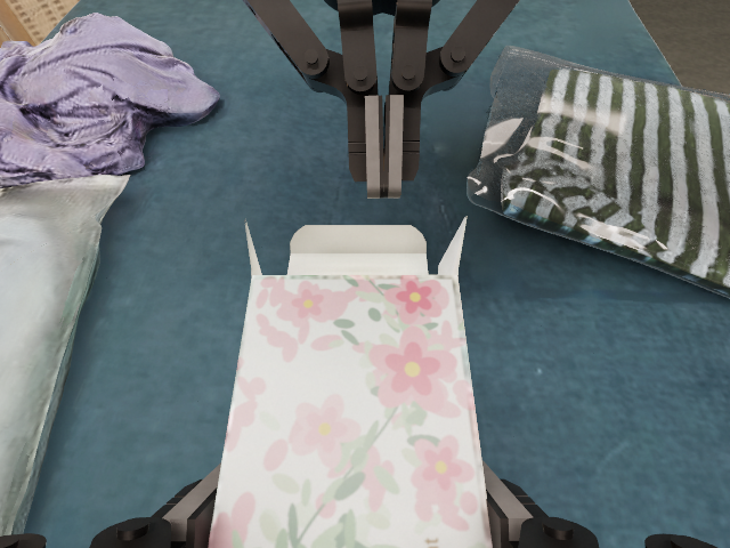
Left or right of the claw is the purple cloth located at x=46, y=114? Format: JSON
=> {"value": "left"}
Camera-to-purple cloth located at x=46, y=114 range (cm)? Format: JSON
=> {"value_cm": 35.7}
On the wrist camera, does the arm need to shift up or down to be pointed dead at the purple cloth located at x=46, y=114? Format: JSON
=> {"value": "up"}
